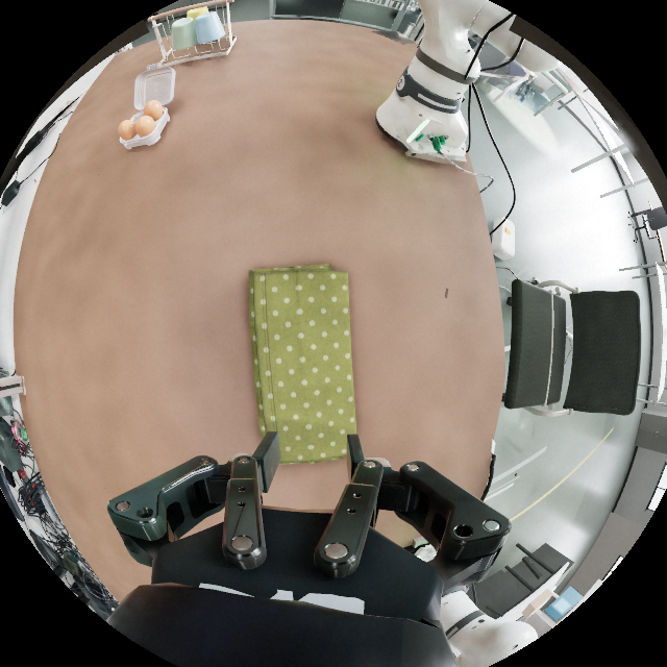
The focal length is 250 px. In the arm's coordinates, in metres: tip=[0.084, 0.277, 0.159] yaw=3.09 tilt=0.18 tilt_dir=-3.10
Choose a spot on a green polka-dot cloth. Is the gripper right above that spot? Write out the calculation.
Green polka-dot cloth: pixel (294, 312)
Where the gripper would land: (297, 380)
Offset right in the image: about -0.002 m
Offset up in the image: about 0.104 m
Image right, in the arm's axes = (cos(yaw), sin(yaw)) = (cos(3.09), sin(3.09)) = (-0.999, 0.052)
Image up, in the arm's axes = (-sin(yaw), cos(yaw)) = (-0.052, -0.999)
Move = offset right * image right + offset up * image up = -0.002 * (-0.999, 0.052) + 0.104 * (-0.052, -0.999) = (-0.003, -0.104) m
Target = tip + move = (0.084, 0.277) + (-0.003, -0.104) = (0.081, 0.173) m
Length of the move = sqrt((-0.003)^2 + (-0.104)^2) = 0.104 m
Lined up (within 0.02 m)? 0.104 >= 0.02, so no
